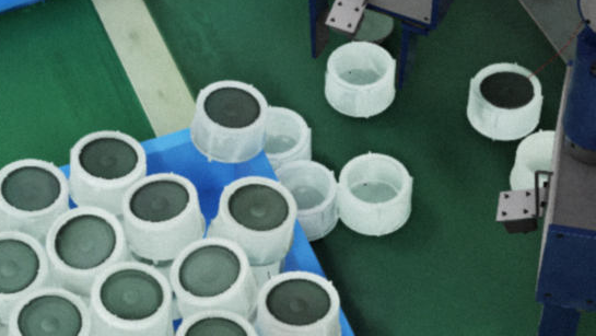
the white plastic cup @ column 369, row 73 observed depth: 5 ft.
